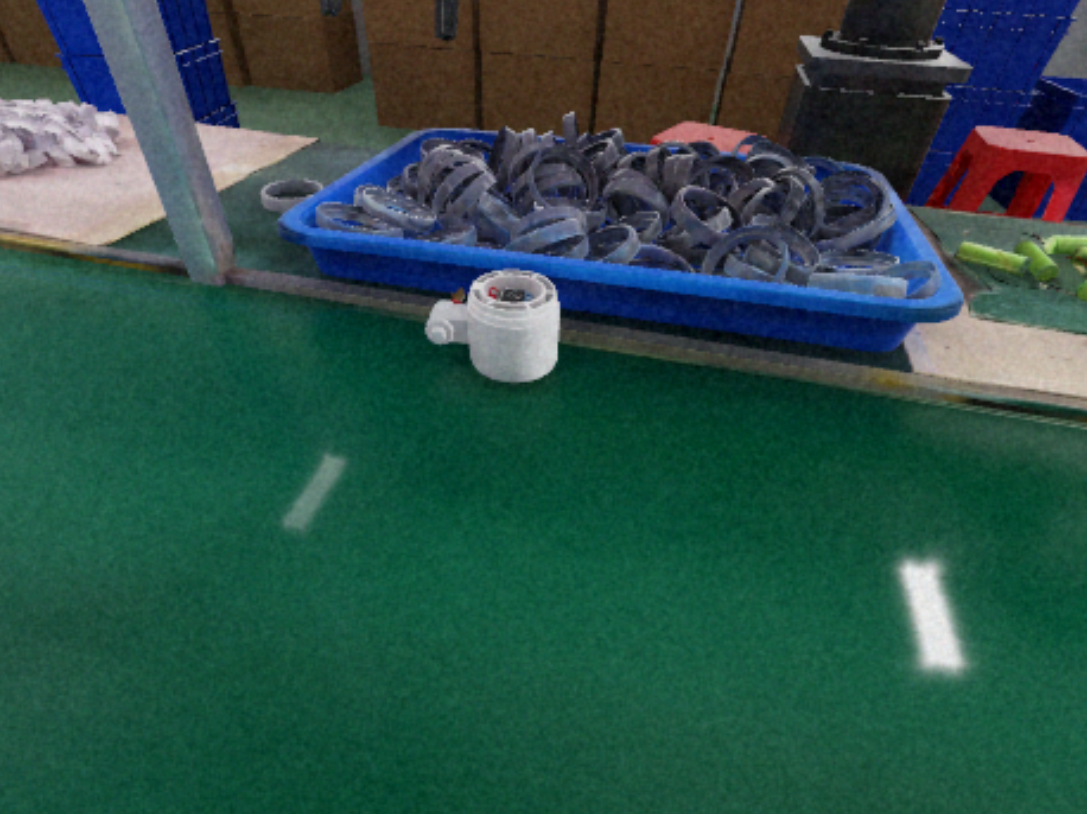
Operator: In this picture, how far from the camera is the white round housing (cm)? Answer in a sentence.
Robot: The white round housing has a depth from the camera of 34.7 cm.
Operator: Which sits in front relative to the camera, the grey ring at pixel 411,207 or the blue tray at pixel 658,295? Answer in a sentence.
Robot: Comparing the grey ring at pixel 411,207 and the blue tray at pixel 658,295, the smaller distance from the camera belongs to the blue tray.
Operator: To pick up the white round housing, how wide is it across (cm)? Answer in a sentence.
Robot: The true width of the white round housing is 8.0 cm.
